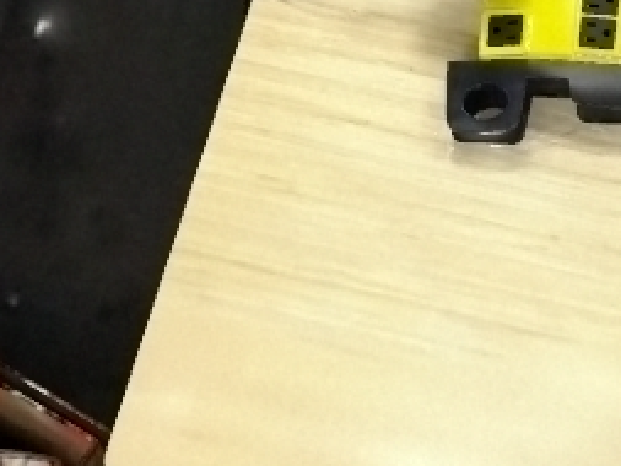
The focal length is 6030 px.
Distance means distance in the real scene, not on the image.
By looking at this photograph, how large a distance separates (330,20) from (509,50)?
0.534ft

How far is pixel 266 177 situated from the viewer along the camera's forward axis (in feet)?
15.504

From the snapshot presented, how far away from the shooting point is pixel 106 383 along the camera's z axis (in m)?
5.607

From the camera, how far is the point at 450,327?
183.26 inches

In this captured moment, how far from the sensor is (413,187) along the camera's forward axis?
4702mm

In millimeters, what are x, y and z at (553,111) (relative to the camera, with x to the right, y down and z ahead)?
(190, -95, 4705)

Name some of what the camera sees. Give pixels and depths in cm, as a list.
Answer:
- yellow power strip (531, 40): 468.2 cm

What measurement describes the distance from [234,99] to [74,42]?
99.4cm

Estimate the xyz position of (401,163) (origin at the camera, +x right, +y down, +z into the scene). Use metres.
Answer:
(0.071, -0.055, 4.711)

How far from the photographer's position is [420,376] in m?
4.645

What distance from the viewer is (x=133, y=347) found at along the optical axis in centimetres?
561.5

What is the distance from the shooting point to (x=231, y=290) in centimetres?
469.6

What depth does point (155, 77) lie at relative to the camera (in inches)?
224.64
